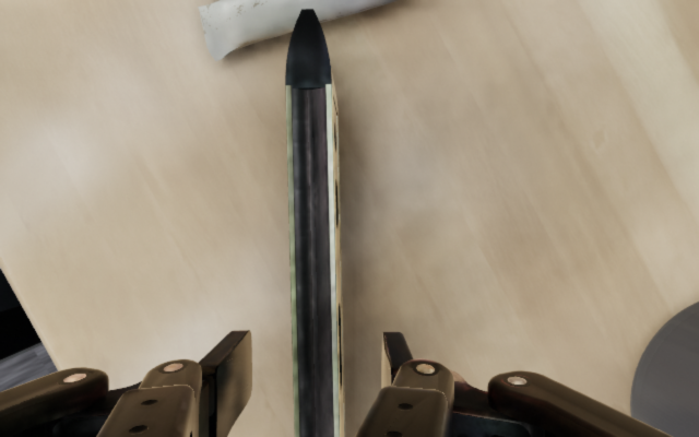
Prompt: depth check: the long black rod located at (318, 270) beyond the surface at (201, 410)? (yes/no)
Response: yes

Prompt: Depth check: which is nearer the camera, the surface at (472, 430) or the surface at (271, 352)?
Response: surface at (472, 430)

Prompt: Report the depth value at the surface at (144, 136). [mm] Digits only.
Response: 175

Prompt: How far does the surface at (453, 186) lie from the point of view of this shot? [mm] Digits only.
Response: 173

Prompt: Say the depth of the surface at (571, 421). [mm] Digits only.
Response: 72

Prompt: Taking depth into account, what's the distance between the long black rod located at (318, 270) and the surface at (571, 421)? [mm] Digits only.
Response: 79

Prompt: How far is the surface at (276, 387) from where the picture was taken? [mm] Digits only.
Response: 176

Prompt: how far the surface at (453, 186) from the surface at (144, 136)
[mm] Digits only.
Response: 128

